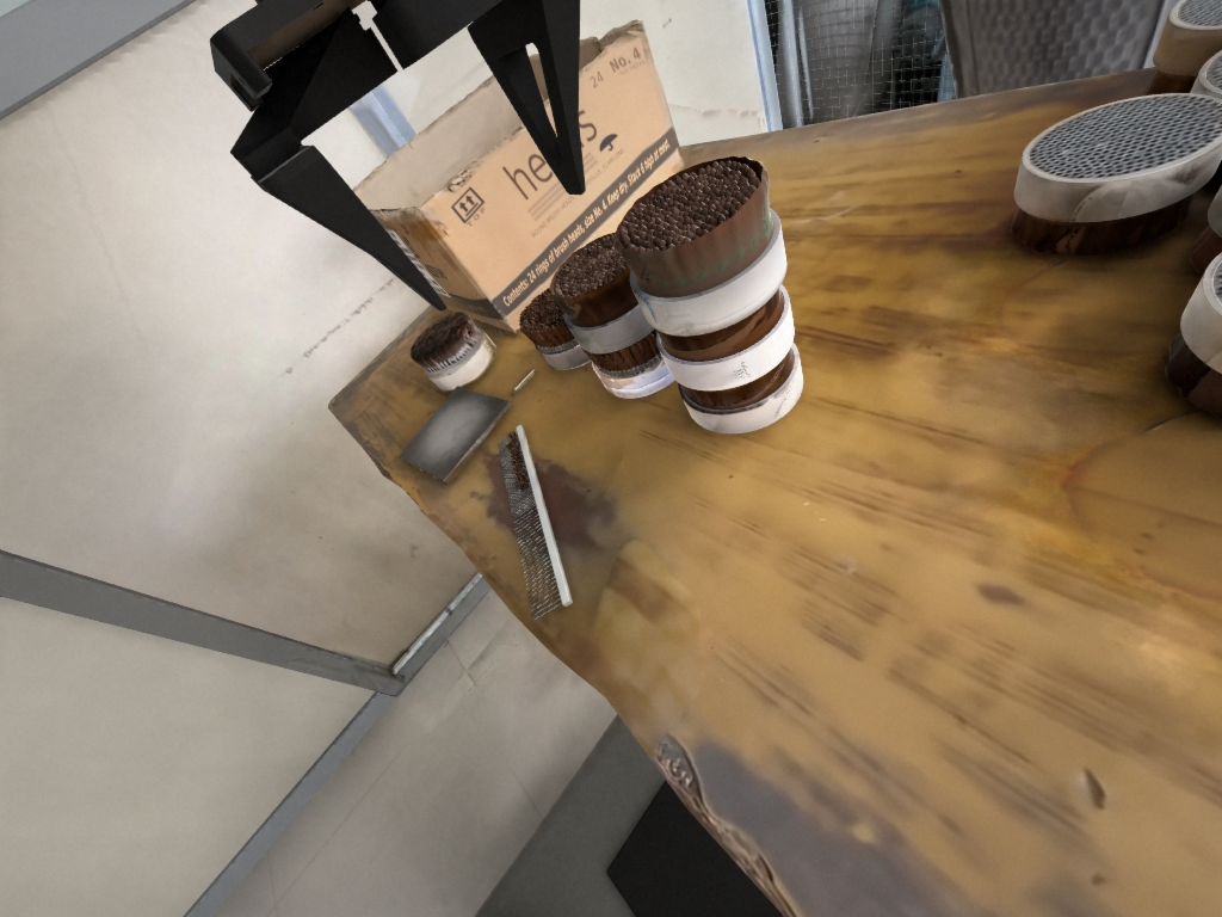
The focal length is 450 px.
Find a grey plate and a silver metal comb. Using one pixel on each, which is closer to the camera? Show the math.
Grey plate: at (439, 461), depth ~ 43.6 cm
Silver metal comb: at (520, 485), depth ~ 36.4 cm
Compare the depths: 36.4 < 43.6
Closer: silver metal comb
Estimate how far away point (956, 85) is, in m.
1.002
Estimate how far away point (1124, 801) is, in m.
0.151
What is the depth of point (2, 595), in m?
0.676
